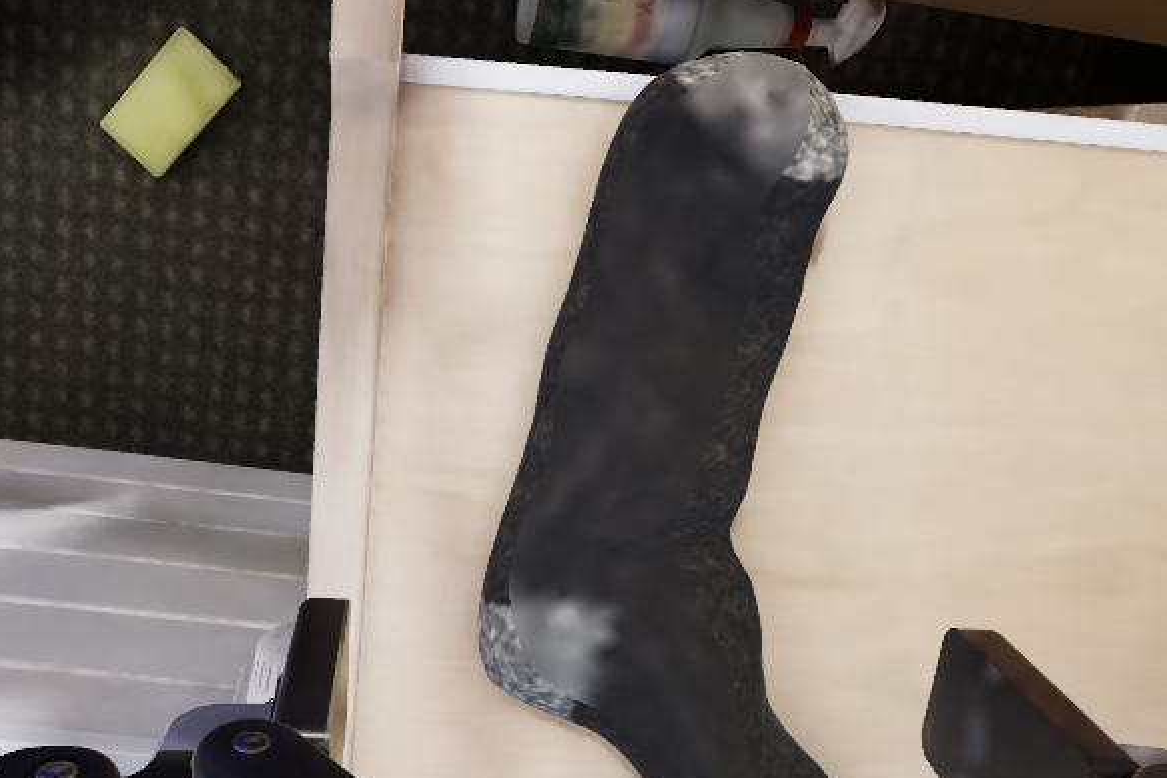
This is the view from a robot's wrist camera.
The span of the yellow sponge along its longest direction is 11.5 cm.
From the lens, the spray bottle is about 88.3 cm away.
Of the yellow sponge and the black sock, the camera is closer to the black sock.
